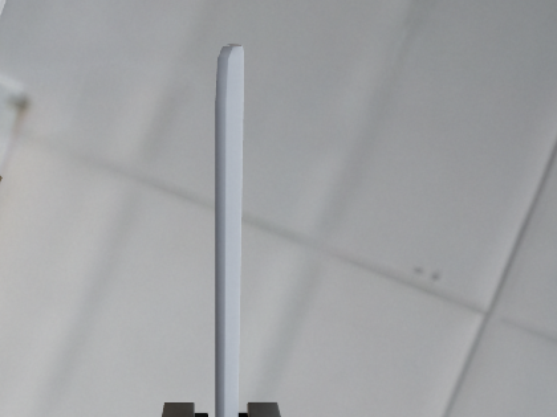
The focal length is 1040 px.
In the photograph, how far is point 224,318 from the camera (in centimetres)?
13.1

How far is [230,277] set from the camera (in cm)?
13.0

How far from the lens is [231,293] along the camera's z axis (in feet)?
0.43

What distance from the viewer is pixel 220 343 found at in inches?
5.21
